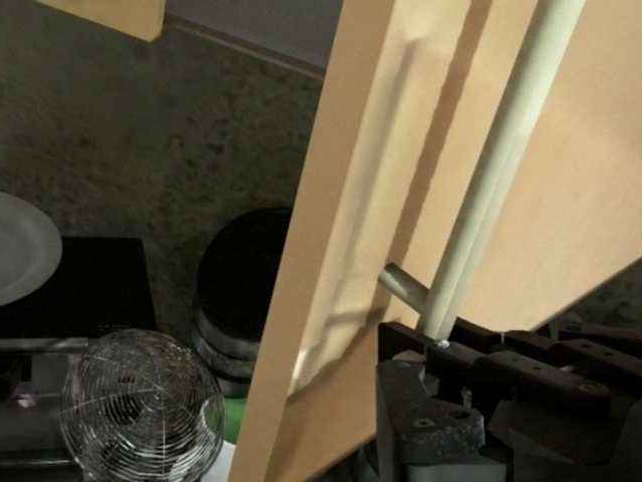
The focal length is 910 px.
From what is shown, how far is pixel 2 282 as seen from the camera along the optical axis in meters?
0.98

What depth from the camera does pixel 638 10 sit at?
35.7 centimetres

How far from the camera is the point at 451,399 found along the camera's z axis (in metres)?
0.28

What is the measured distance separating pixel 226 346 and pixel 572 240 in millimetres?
471

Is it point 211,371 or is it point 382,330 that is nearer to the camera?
point 382,330

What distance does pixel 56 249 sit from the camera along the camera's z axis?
1.02 metres

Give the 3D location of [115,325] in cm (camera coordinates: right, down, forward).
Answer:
(-22.1, 9.1, 96.9)

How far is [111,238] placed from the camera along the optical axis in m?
1.09

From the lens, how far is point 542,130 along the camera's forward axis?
354 millimetres

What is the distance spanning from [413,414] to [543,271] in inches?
9.57

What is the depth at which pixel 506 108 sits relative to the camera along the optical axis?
0.863 ft

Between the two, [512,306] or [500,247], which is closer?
[500,247]

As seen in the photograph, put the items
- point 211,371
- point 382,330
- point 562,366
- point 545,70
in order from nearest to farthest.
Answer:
point 545,70, point 562,366, point 382,330, point 211,371

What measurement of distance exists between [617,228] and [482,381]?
27.5 centimetres

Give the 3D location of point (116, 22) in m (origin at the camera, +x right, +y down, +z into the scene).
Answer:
(-0.157, -0.167, 0.691)

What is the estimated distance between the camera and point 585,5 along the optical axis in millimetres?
320

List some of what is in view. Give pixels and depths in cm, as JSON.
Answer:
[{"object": "round wire utensil", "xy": [219, 401], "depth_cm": 83.5}]

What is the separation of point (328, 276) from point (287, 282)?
0.02 metres
